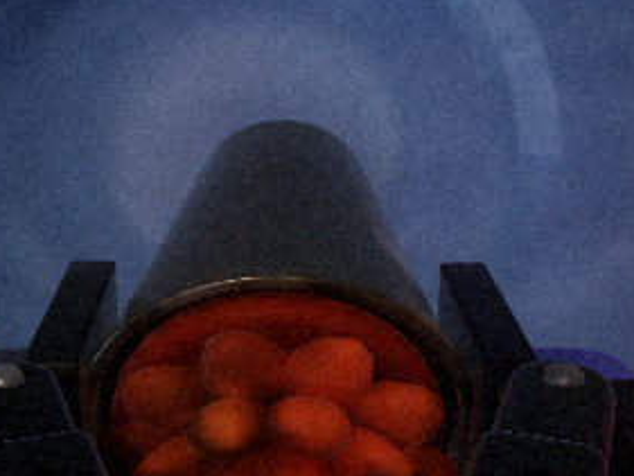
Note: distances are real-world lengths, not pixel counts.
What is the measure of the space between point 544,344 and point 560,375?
3.25 inches

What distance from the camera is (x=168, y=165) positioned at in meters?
0.23

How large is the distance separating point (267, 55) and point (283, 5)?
0.44 inches

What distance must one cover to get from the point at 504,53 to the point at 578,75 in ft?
0.06

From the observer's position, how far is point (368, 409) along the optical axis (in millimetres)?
136

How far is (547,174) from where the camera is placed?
8.57 inches

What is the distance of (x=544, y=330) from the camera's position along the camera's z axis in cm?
20.8

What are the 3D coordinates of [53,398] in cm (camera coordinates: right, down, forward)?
(-2.9, 1.8, 12.1)

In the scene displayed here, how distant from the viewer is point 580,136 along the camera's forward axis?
20.9 cm

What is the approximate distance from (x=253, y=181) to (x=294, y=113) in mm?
74

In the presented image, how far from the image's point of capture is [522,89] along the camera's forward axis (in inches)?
8.65

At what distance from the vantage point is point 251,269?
0.14 meters

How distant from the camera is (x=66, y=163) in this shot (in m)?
0.23

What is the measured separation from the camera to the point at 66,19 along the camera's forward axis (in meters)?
0.22

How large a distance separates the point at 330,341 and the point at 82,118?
0.378 feet

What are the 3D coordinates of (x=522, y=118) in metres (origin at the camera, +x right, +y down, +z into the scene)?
(0.041, -0.024, 0.221)

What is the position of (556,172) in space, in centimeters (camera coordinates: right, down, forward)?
(4.7, -1.3, 21.6)
